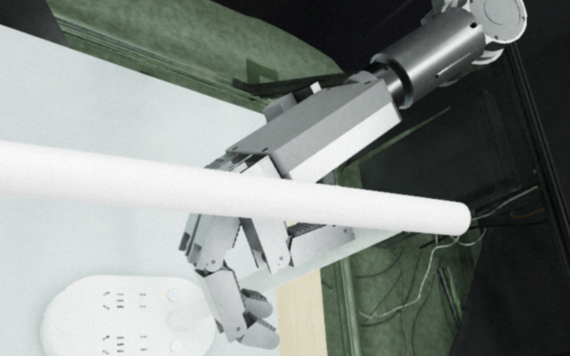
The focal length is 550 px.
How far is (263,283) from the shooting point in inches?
18.45

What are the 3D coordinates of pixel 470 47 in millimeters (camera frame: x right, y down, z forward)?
(152, -107, 439)

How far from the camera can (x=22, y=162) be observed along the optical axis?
0.239 metres

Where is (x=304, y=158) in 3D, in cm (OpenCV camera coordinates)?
(1.3, -1.3, 35.6)

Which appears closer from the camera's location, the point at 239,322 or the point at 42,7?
the point at 239,322

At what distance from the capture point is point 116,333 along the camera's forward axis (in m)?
0.562

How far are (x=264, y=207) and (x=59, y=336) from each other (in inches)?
13.23

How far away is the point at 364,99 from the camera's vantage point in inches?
14.66

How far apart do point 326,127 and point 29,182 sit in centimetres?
18.5

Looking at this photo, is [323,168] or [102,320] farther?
[102,320]

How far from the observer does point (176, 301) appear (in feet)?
2.012

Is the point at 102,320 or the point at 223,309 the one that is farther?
the point at 102,320

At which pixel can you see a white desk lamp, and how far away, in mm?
(176, 187), 271 mm

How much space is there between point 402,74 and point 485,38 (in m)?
0.086

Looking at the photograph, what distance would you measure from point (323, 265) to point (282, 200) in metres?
0.138

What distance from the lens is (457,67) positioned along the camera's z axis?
44.1cm

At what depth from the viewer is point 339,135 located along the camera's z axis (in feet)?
1.202

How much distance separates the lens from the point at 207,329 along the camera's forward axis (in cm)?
62.2
